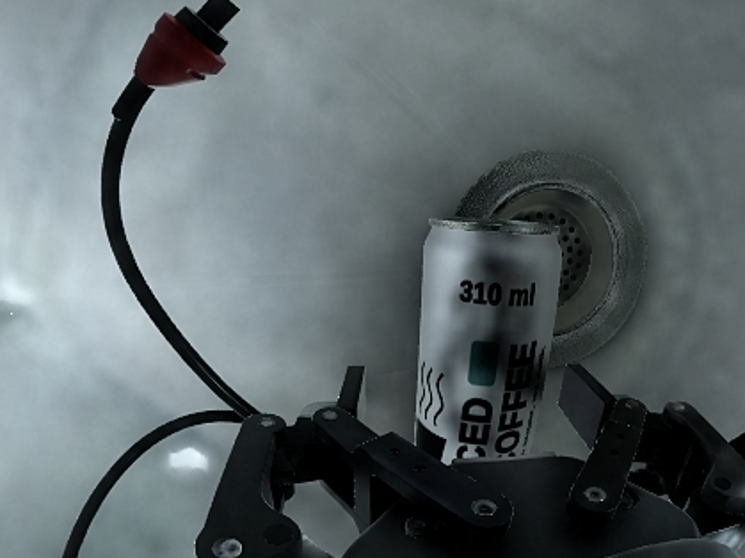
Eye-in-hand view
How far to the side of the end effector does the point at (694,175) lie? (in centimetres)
right 13.0

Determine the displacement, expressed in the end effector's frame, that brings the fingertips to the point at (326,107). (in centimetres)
left 6.1, then up 12.2, then forward 2.6

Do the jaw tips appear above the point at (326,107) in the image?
no

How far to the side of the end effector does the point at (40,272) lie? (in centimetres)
left 27.0

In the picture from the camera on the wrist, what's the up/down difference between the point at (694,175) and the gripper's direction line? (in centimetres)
up 10.1

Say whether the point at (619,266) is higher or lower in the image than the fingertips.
higher

